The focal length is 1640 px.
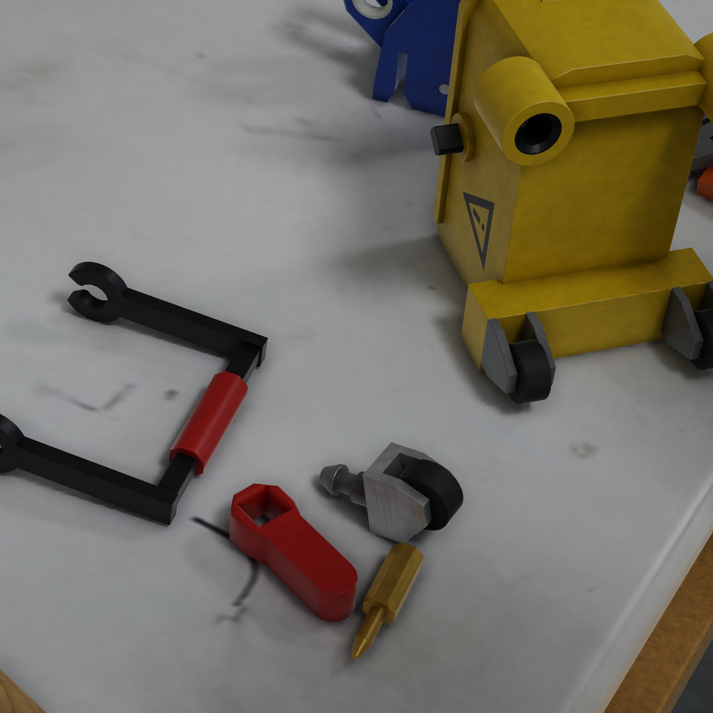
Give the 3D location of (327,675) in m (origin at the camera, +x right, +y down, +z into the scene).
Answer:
(-0.010, 0.107, 0.552)

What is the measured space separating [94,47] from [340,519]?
12.83 inches

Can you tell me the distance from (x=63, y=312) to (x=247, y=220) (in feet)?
0.321

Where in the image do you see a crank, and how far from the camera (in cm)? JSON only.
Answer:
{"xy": [335, 576], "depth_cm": 56.2}

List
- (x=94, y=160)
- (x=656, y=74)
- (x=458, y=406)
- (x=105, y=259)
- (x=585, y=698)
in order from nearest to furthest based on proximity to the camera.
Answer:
(x=585, y=698)
(x=656, y=74)
(x=458, y=406)
(x=105, y=259)
(x=94, y=160)

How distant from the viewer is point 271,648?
0.559 metres

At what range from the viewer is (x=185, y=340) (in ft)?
2.184

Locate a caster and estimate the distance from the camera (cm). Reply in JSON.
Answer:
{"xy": [399, 497], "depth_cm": 57.7}

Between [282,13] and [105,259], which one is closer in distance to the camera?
[105,259]

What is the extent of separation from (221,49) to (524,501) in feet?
1.051

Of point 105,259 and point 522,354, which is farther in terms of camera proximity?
point 105,259

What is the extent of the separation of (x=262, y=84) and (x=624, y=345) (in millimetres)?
236

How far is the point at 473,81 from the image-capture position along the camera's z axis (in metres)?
0.651

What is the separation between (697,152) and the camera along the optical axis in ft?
2.468

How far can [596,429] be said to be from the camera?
64.4 cm

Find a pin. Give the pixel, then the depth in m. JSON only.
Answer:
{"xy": [398, 572], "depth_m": 0.570}

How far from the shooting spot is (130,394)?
64.2 cm

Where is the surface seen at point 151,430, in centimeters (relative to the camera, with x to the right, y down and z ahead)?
(-7.9, 2.9, 62.8)

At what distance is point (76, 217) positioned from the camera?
718 mm

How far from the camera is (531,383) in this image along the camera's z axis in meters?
0.629

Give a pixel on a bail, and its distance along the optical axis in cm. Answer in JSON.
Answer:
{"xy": [57, 462], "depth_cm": 59.1}
